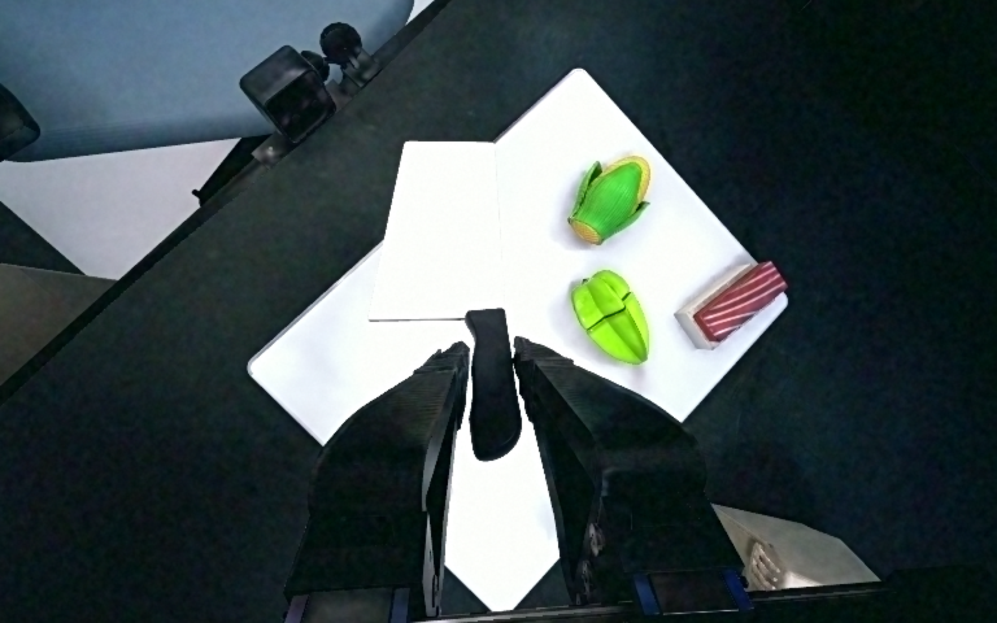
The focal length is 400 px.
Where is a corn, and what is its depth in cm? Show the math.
Position in the image: (619, 200)
Opposite edges: (591, 227), (636, 163)
Size in pixels = √((636 − 591)² + (227 − 163)²) = 78 px
Actual size ≈ 5.6 cm
Distance = focal length × actual size ÷ size in pixels = 400 × 5.6 ÷ 78 = 28.7 cm
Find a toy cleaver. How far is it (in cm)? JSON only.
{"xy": [445, 178], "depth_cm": 19.0}
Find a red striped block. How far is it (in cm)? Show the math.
Position in the image: (743, 304)
Opposite edges: (702, 331), (778, 272)
Size in pixels = √((778 − 702)² + (331 − 272)²) = 96 px
Actual size ≈ 7.7 cm
Distance = focal length × actual size ÷ size in pixels = 400 × 7.7 ÷ 96 = 32.1 cm
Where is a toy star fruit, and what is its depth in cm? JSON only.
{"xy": [621, 334], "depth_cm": 29.5}
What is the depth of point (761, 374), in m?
0.353
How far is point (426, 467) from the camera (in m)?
0.072
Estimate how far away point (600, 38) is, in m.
0.345
